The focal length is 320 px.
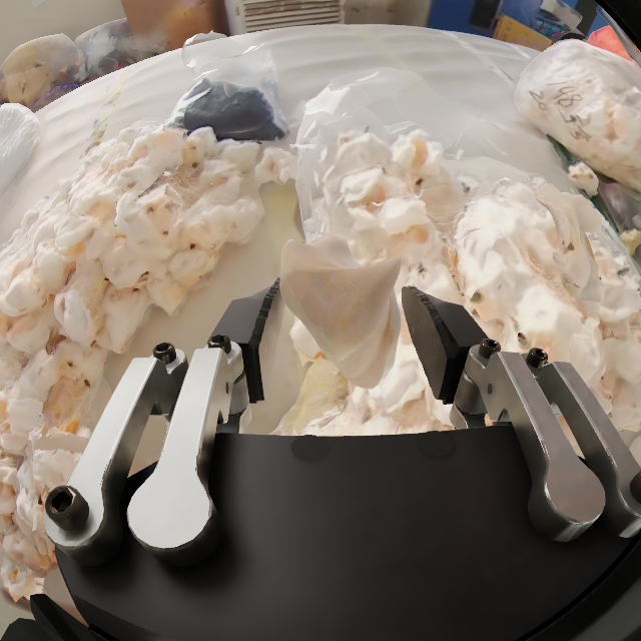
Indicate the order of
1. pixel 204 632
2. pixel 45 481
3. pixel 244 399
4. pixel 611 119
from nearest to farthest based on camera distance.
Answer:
pixel 204 632
pixel 244 399
pixel 45 481
pixel 611 119

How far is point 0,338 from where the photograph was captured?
0.217m

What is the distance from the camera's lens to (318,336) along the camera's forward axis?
0.327ft

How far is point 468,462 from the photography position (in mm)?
43

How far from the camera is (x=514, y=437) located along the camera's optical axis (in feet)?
0.152

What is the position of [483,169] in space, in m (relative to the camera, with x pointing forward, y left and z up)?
(0.319, -0.193, 0.179)

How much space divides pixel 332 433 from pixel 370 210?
7.03 inches

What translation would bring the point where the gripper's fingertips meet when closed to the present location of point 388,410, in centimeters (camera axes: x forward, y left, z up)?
(7.4, -3.6, -7.4)

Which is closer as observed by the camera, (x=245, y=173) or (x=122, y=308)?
(x=122, y=308)

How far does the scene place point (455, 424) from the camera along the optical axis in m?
0.079

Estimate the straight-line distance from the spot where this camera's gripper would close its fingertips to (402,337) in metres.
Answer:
0.106

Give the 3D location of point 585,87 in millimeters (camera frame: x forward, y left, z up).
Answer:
(282, -410, 361)

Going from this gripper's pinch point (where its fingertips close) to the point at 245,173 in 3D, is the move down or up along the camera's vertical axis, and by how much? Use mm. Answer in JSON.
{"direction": "up", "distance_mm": 174}

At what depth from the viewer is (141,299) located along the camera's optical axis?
0.301 metres

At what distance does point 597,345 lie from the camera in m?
0.156

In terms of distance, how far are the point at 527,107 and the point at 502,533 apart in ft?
2.161

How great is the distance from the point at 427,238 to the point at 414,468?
226mm

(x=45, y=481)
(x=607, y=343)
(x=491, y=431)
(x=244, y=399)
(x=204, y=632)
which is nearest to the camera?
(x=204, y=632)

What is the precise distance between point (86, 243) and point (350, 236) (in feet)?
0.794

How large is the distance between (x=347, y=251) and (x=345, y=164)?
0.226 m

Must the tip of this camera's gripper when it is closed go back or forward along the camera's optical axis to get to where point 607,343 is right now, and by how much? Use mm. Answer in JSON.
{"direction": "forward", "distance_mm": 64}

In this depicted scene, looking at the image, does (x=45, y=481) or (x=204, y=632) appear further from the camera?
(x=45, y=481)

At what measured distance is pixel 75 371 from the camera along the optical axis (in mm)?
251

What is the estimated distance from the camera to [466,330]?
85mm

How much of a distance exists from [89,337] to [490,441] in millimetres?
326

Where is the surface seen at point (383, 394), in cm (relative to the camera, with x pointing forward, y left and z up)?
(20.7, -4.1, -4.9)

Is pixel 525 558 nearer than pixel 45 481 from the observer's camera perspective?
Yes
